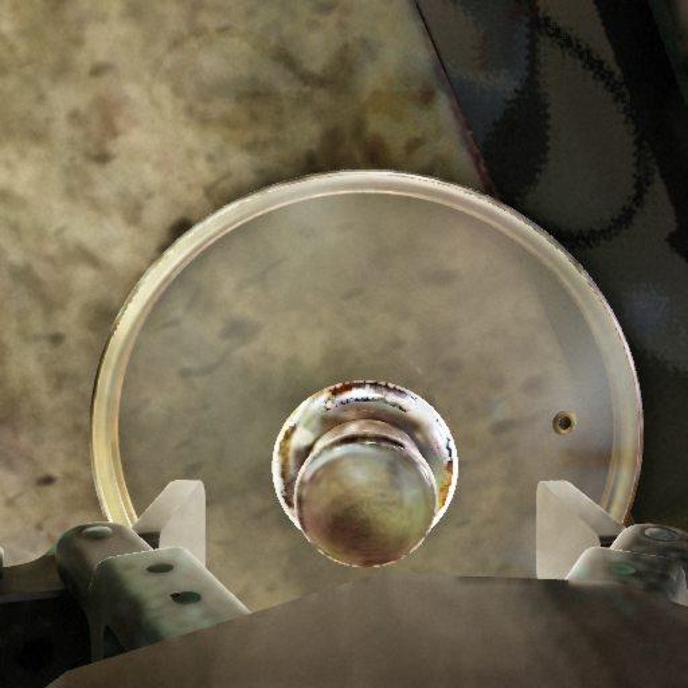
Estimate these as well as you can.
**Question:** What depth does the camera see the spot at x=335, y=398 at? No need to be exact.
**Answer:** It's roughly 24 cm from the lens.

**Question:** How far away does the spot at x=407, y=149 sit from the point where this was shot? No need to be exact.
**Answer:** 25 cm, roughly.

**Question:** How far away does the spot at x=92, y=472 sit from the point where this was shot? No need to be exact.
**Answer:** Depth: 28 cm.

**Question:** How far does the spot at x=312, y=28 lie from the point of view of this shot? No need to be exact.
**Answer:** About 24 cm from the camera.

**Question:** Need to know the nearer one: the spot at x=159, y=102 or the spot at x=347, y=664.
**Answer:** Looks like the spot at x=347, y=664.

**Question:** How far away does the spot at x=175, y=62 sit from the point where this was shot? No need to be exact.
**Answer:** It's about 25 cm away.

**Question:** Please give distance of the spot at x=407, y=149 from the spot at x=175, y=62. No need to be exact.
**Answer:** Around 8 cm.

